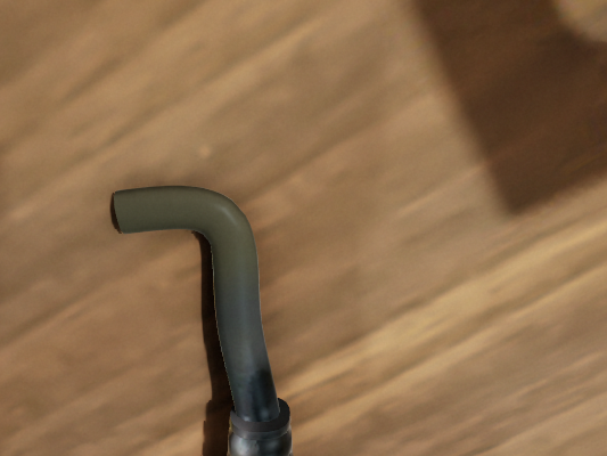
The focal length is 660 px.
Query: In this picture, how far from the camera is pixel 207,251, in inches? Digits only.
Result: 4
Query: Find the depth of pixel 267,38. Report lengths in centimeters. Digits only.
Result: 8
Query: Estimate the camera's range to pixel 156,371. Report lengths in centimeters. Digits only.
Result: 11
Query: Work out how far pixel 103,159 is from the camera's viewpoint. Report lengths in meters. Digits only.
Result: 0.09
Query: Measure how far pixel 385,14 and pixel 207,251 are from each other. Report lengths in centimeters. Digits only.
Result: 4
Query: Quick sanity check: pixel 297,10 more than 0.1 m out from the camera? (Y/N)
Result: N
